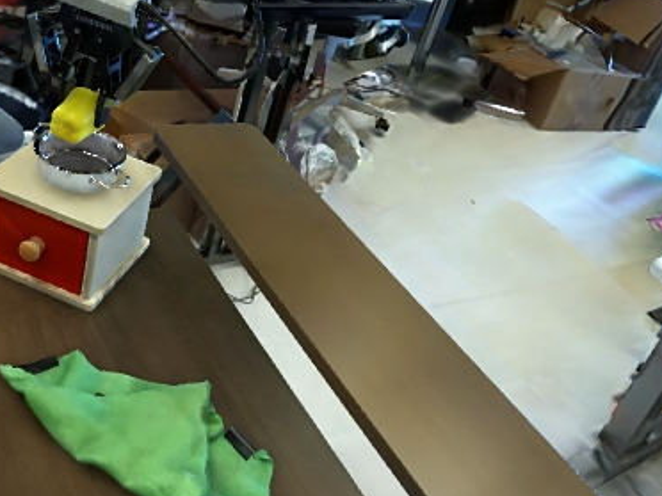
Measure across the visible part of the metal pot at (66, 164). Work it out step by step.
Actual size ≈ 9.4 cm
Edge pixels: (37, 157), (125, 157)
Size in pixels = 125 − 37 = 88 px
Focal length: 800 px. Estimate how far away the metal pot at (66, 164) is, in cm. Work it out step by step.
Depth = focal length × actual size ÷ size in pixels = 800 × 9.4 ÷ 88 = 85.5 cm
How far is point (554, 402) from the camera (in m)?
2.005
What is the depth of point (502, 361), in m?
2.096
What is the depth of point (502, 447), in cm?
65.7
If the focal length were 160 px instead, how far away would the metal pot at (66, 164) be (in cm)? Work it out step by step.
Depth = focal length × actual size ÷ size in pixels = 160 × 9.4 ÷ 88 = 17.1 cm
